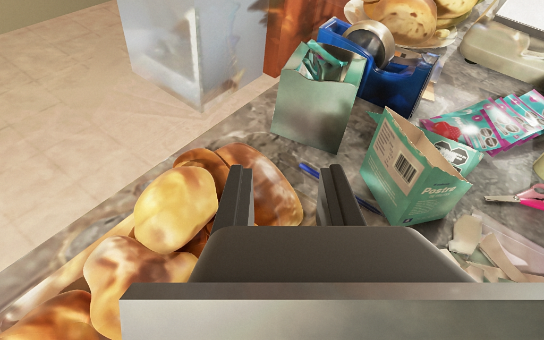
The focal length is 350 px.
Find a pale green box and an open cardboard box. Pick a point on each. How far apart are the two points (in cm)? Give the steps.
Pale green box: at (328, 108), depth ≈ 48.4 cm
Open cardboard box: at (409, 196), depth ≈ 41.9 cm
Gap across the image ≈ 14.6 cm
Depth gap = 48.4 − 41.9 = 6.5 cm
Total distance = √(gap across the image² + depth gap²) = √(14.6² + 6.5²) = 16.0 cm
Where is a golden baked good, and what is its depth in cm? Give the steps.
Position in the image: (182, 190)
Edge pixels: (140, 242), (209, 172)
Apparent size = √((209 − 140)² + (242 − 172)²) = 98 px
True size ≈ 10.0 cm
Distance from the camera = focal length × true size ÷ apparent size = 350 × 10.0 ÷ 98 = 35.7 cm
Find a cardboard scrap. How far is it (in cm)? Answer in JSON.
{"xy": [490, 239], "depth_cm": 45.7}
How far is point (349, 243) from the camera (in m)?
0.032
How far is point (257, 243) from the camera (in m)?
0.032
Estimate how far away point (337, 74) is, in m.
0.526
